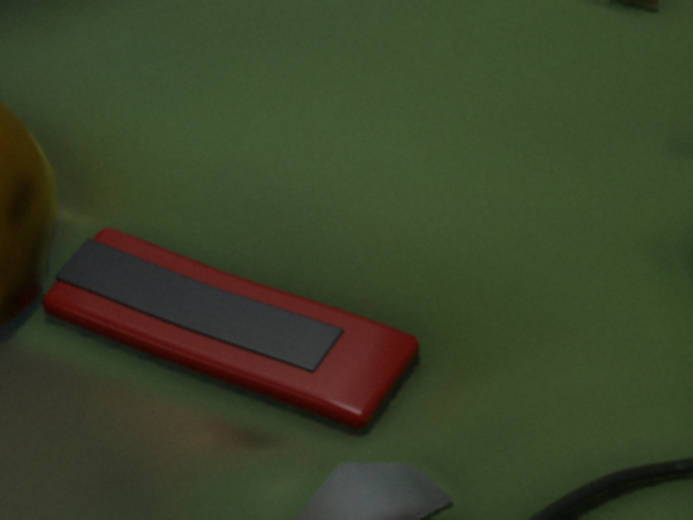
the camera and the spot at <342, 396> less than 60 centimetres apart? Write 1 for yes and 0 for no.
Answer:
0
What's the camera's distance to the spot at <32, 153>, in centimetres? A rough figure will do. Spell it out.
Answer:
eighty-nine centimetres
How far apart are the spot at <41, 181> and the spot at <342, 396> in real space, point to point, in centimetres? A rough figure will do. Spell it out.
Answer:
thirteen centimetres
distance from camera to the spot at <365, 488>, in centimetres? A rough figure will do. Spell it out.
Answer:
eighty-two centimetres
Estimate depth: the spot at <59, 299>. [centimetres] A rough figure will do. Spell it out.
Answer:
eighty-six centimetres
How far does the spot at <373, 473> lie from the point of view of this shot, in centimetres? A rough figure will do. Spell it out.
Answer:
eighty-two centimetres
